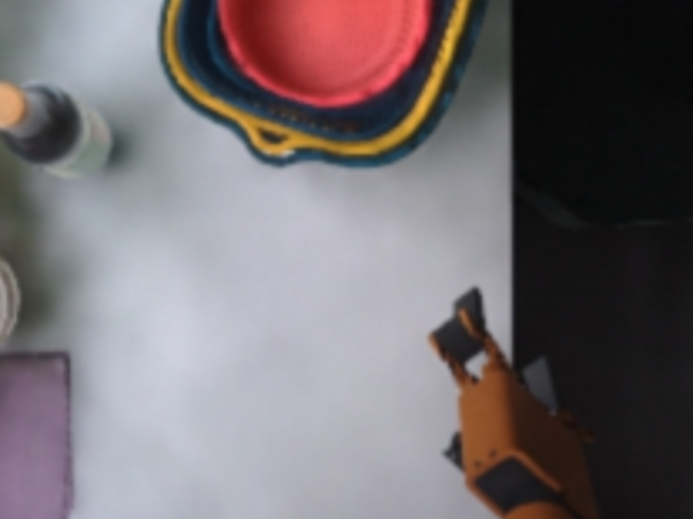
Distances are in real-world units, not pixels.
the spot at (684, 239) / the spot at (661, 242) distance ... 3.7 cm
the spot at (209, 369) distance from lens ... 95.9 cm
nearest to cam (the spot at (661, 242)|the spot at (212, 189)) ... The spot at (212, 189)
